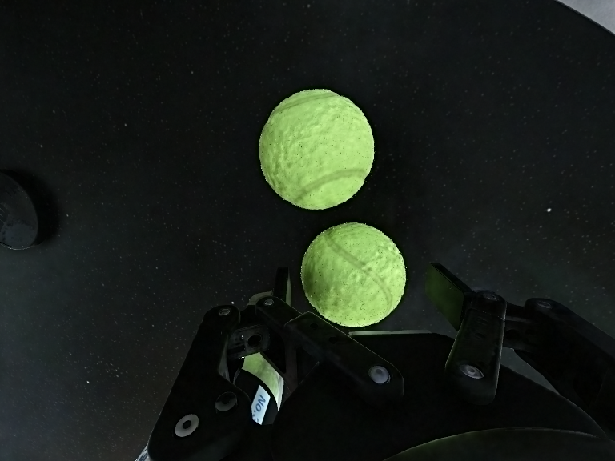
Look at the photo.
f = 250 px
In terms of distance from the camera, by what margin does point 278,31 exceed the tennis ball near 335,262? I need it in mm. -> 28 millimeters
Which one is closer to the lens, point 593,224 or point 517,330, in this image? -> Point 517,330
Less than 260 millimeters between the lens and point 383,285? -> Yes
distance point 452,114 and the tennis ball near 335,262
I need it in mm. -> 126 millimeters
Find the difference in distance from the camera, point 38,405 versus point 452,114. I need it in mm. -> 161 millimeters
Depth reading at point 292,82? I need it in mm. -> 176 millimeters
